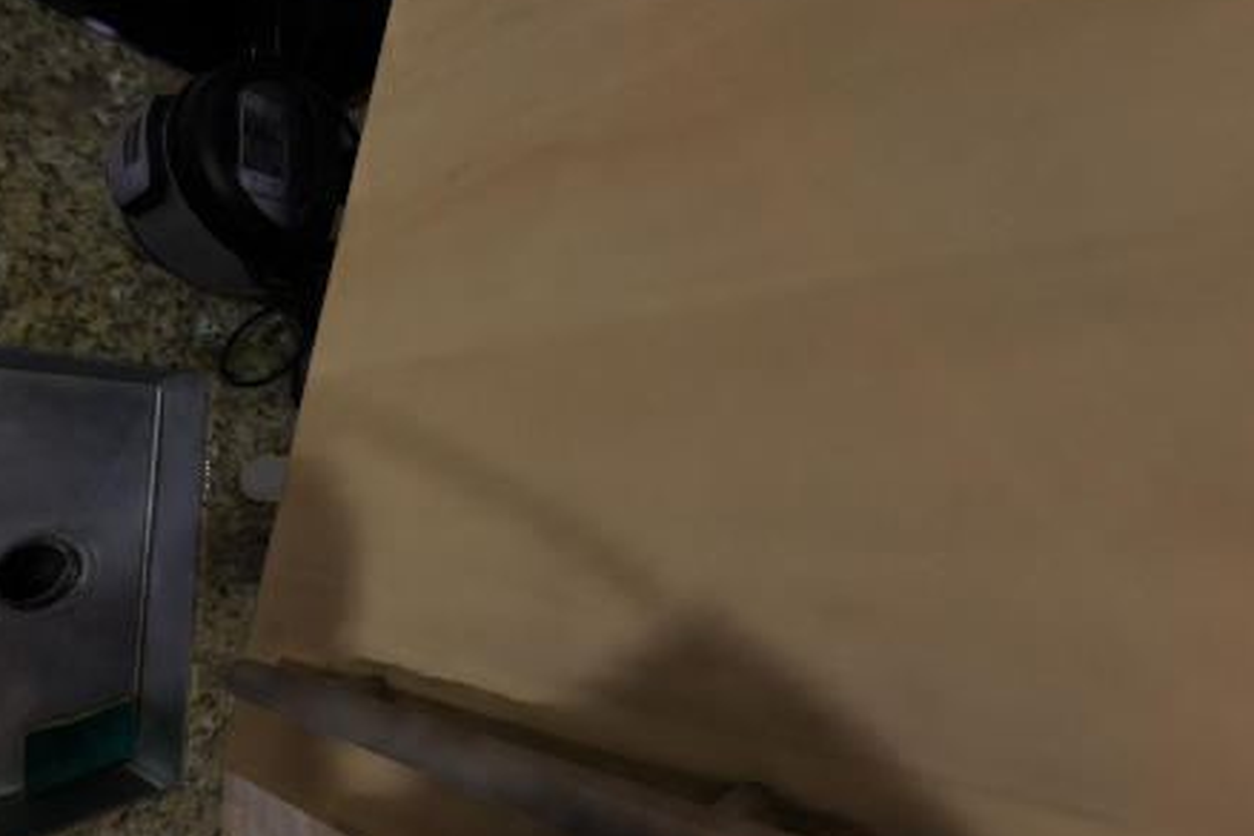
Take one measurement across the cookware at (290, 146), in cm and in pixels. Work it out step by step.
True size: about 18.5 cm
Edges: (215, 222), (334, 103)
Size in pixels = sqrt((334 - 215)^2 + (222 - 103)^2) = 168 px
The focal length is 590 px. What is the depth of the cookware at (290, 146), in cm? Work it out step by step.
Depth = focal length * true size / size in pixels = 590 * 18.5 / 168 = 65.0 cm
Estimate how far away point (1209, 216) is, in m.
0.11
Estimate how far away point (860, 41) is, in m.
0.16
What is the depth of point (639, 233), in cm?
18.5
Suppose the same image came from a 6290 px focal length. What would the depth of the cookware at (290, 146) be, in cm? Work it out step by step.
Depth = focal length * true size / size in pixels = 6290 * 18.5 / 168 = 692.6 cm
